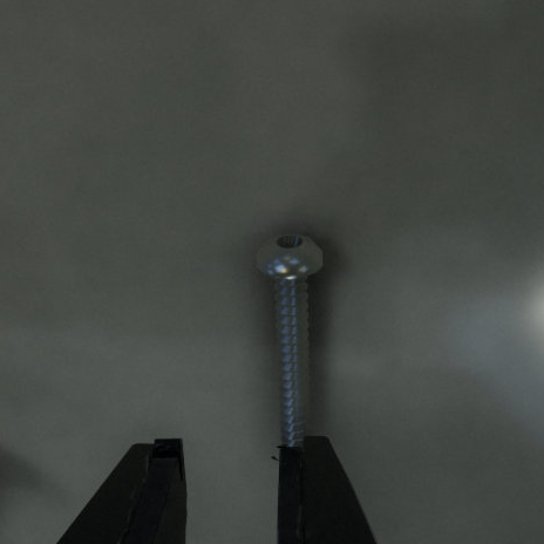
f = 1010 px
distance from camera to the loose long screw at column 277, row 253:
4.7 inches
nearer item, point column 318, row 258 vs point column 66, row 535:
point column 66, row 535
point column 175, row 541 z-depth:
3.9 inches
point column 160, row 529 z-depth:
3.5 inches
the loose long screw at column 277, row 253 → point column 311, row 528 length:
1.6 inches
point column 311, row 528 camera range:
3.3 inches
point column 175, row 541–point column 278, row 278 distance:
1.4 inches
